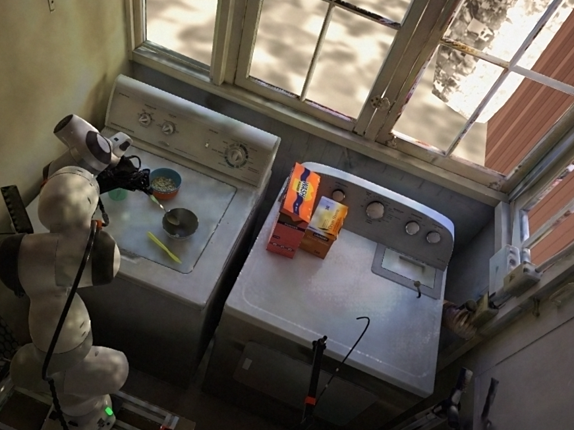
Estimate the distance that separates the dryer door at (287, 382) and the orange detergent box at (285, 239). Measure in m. ~0.57 meters
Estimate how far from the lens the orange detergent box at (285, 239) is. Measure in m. ~1.56 meters
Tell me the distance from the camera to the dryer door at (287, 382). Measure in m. ~1.71 meters
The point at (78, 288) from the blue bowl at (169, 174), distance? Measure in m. ~0.54 meters
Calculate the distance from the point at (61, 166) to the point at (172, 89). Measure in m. ~0.93 meters
